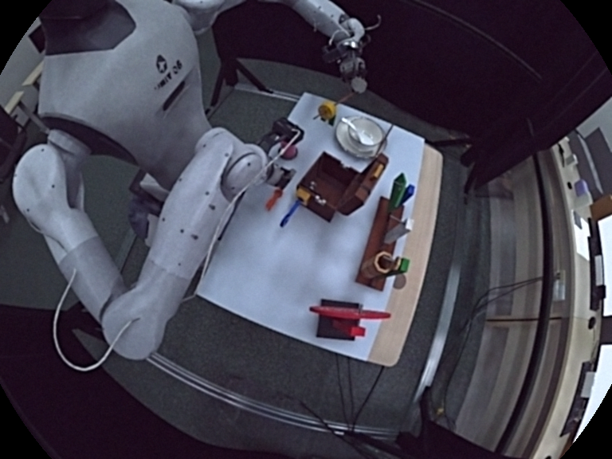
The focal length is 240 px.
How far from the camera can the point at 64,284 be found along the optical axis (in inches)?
42.53

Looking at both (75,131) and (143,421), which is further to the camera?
(143,421)

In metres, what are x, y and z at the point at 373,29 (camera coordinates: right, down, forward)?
(0.471, -1.401, 1.184)

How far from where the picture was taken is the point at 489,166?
4.322 ft

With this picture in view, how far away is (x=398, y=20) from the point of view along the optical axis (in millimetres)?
1025

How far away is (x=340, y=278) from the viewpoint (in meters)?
0.619

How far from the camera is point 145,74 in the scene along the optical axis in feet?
0.790

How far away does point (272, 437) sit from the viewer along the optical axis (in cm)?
95.9

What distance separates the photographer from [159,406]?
3.103 feet

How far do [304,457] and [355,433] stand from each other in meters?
0.344

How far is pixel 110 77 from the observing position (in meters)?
0.202

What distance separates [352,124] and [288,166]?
0.245 metres

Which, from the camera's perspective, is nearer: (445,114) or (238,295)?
(238,295)

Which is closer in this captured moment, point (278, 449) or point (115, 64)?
point (115, 64)

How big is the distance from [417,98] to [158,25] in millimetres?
1827

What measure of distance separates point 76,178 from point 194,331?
1.093 m

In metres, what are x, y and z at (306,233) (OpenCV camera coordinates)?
(0.001, 0.012, 0.649)
